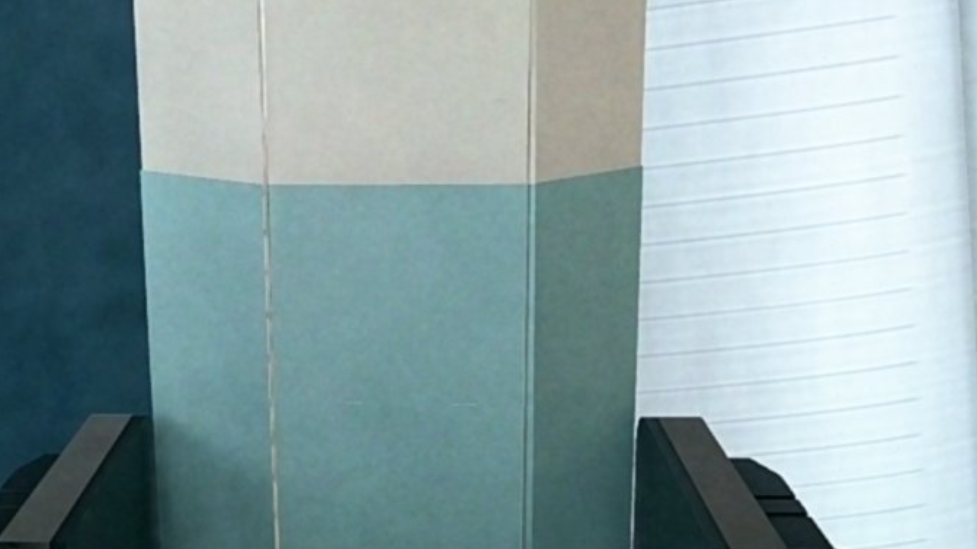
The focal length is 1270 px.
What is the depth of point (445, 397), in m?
0.133
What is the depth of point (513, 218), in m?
0.129
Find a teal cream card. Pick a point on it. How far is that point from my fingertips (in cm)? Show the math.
Where the fingertips would meet: pixel (392, 500), depth ~ 15.0 cm
Teal cream card: pixel (428, 461), depth ~ 13.5 cm
Forward = object depth - fingertip depth = 13.5 - 15.0 = -1.5 cm
Right of the fingertips ~ 0.3 cm
Down from the fingertips ~ -0.8 cm
Total distance = sqrt(forward**2 + right**2 + down**2) = sqrt((-1.5)**2 + 0.3**2 + (-0.8)**2) = 1.7 cm
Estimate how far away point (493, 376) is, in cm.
13.2
